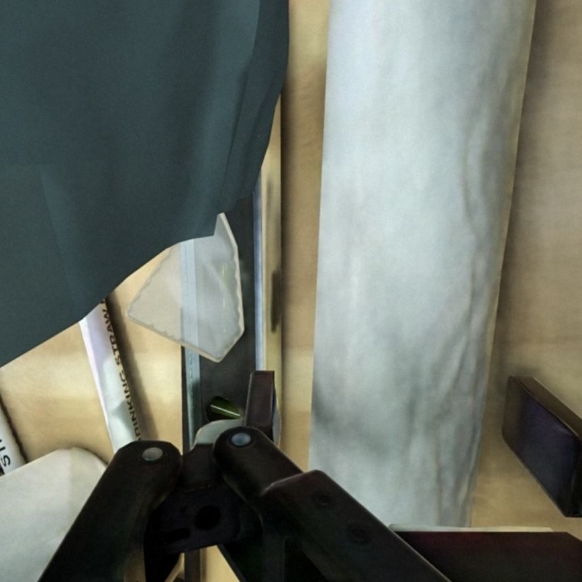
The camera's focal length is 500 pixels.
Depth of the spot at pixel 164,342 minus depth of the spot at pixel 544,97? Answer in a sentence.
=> The additional distance from the camera to the spot at pixel 164,342, beyond the spot at pixel 544,97, is 0.096 m.
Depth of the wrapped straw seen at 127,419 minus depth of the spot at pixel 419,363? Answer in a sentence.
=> The additional distance from the camera to the wrapped straw seen at 127,419, beyond the spot at pixel 419,363, is 0.115 m.
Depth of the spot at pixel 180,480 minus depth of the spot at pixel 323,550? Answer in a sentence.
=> The additional distance from the camera to the spot at pixel 180,480, beyond the spot at pixel 323,550, is 0.028 m.
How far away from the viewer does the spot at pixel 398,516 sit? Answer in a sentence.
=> In camera coordinates, the spot at pixel 398,516 has a depth of 0.146 m.
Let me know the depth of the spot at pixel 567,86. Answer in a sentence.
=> From where the picture was taken, the spot at pixel 567,86 is about 0.147 m away.
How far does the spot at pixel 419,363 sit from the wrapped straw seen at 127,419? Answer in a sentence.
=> The segment joining the wrapped straw seen at 127,419 and the spot at pixel 419,363 has a length of 0.168 m.
